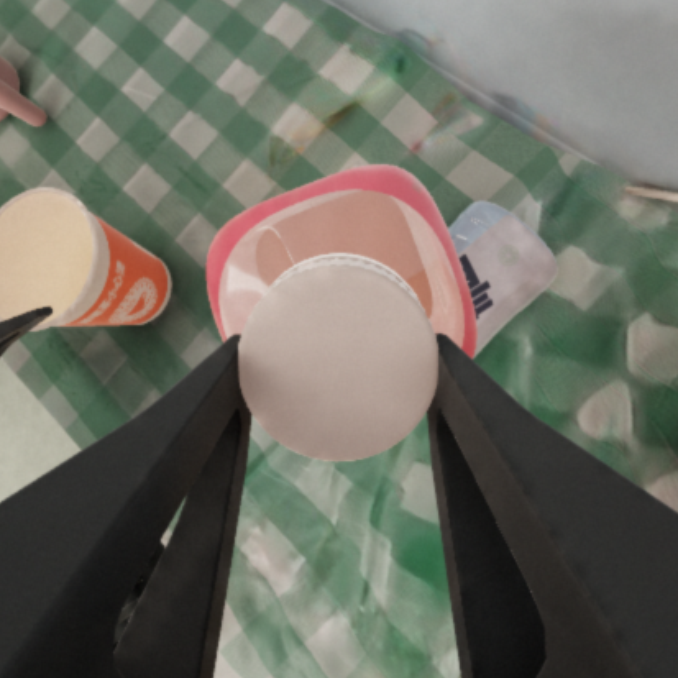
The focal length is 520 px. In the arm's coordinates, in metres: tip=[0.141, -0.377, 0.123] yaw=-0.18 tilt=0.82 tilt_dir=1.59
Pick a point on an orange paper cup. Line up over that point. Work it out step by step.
Orange paper cup: pixel (45, 230)
Going straight down, the gripper lands at: (398, 371)
Error right in the picture ≈ -0.262 m
Error up in the picture ≈ 0.104 m
Picture right, in the arm's axes = (cos(yaw), sin(yaw)) = (cos(-0.18), sin(-0.18)) = (0.984, -0.179)
Picture up, in the arm's axes = (-sin(yaw), cos(yaw)) = (0.179, 0.984)
Move = error right × picture right + error up × picture up = -0.262 × (0.984, -0.179) + 0.104 × (0.179, 0.984) = (-0.239, 0.149) m
Target = tip + move = (0.141, -0.377) + (-0.239, 0.149) = (-0.098, -0.228) m
Distance to move = √((-0.239)² + 0.149²) = 0.282 m
Lined up to begin with (within 0.02 m)? 0.282 ≥ 0.02, so no
